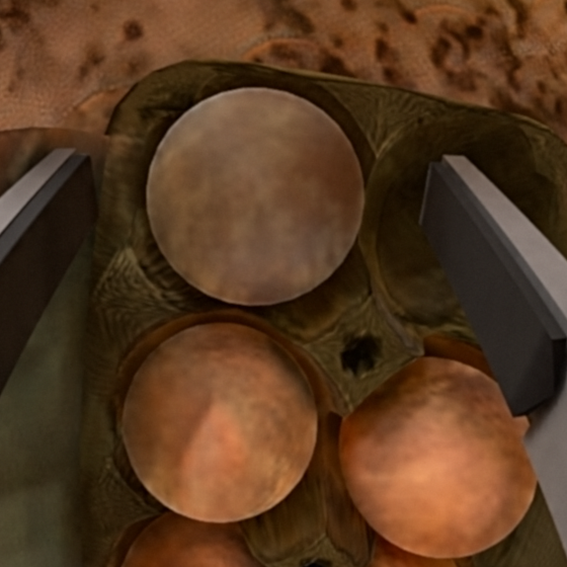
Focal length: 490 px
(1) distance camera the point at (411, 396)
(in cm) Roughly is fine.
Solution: Roughly 9 cm from the viewpoint.
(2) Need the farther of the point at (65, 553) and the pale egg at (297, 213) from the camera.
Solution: The farther one is the point at (65, 553).
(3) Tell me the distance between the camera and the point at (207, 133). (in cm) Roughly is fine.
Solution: I'd estimate 7 cm.
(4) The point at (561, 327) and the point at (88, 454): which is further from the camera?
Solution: The point at (88, 454) is further.
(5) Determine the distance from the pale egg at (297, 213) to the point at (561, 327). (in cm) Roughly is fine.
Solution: Somewhere around 4 cm.
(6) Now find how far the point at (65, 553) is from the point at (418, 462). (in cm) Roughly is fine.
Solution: About 9 cm, straight-line.
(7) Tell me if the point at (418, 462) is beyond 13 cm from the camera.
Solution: no
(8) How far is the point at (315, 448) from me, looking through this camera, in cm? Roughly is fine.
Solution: Maybe 11 cm.
